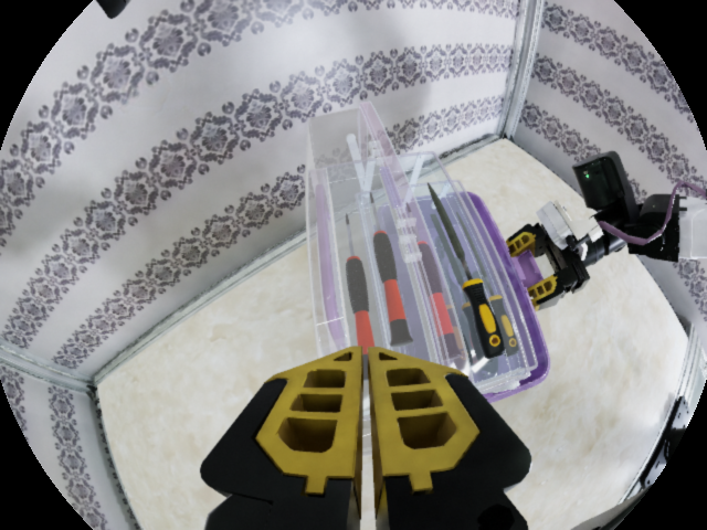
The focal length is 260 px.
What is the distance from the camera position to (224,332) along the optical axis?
340mm

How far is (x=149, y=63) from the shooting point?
13.5 cm

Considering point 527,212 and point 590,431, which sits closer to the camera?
point 590,431

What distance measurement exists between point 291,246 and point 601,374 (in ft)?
1.829

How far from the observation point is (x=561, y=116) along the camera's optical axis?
0.376 meters

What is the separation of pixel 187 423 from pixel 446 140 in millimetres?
701

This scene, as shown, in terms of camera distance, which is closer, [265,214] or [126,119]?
[126,119]

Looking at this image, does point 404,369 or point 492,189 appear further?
point 492,189

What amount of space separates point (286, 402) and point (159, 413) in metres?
0.424

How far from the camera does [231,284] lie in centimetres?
40.3

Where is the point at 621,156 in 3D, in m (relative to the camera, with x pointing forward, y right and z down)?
(0.289, 0.566, -0.230)

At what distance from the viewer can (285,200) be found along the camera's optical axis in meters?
0.377

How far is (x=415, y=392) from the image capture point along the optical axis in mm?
56

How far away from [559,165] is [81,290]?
998mm

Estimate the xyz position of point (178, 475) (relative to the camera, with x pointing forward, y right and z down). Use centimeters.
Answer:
(22.6, -26.3, 31.6)

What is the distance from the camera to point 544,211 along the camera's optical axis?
209 mm

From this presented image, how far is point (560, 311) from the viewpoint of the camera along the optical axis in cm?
29.4
